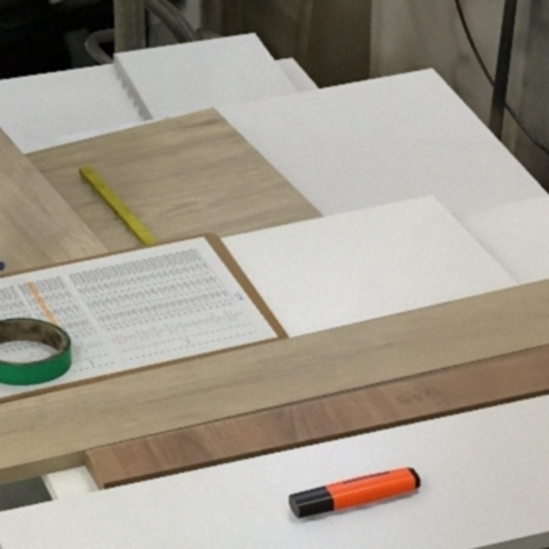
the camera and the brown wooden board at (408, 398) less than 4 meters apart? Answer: yes
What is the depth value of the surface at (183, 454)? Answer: roughly 2.45 meters
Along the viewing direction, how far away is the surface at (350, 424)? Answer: roughly 2.49 meters
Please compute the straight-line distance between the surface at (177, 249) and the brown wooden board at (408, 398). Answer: roughly 0.37 meters
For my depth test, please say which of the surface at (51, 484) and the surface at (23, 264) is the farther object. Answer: the surface at (23, 264)
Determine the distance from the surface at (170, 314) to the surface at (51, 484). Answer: roughly 0.30 meters
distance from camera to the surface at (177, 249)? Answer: roughly 2.79 meters
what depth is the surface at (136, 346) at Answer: roughly 2.63 meters
